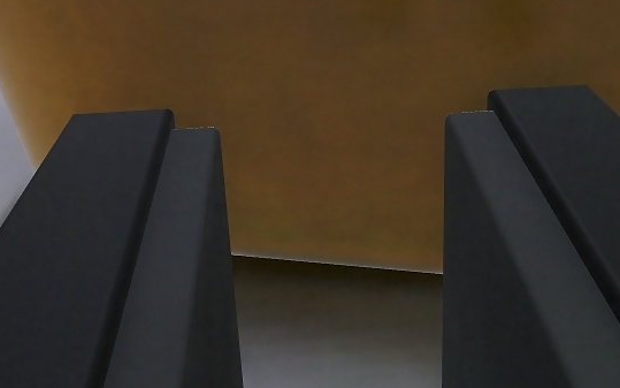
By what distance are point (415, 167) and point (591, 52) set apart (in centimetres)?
2.7

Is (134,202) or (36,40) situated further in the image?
(36,40)

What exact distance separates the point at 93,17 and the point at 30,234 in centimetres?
8.2

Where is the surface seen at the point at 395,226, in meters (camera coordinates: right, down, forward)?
(0.011, 0.004, 0.129)

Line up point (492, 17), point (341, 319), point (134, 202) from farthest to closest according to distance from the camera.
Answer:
point (341, 319) > point (492, 17) > point (134, 202)

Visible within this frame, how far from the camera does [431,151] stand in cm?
12.1

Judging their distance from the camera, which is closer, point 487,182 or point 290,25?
point 487,182

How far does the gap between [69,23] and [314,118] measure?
3.5 cm

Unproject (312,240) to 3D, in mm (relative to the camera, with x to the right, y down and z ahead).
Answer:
(0, 6, 135)

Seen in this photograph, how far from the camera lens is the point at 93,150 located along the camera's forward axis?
0.056 metres

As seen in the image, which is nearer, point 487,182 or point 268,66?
point 487,182

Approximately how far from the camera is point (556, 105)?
2.32 inches

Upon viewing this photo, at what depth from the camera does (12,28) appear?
133mm

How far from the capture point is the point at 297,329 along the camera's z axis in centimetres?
12.9

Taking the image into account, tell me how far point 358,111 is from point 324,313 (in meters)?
0.029

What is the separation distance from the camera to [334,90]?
4.71 inches

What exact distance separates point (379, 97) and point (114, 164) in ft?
0.224

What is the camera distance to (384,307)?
0.133m

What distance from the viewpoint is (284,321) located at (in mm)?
131

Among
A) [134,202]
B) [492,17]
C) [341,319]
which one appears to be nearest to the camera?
[134,202]

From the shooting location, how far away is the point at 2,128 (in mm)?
212

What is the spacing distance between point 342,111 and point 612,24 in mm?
34

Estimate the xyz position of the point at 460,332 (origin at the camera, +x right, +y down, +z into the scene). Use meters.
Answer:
(0.009, 0.009, 0.061)
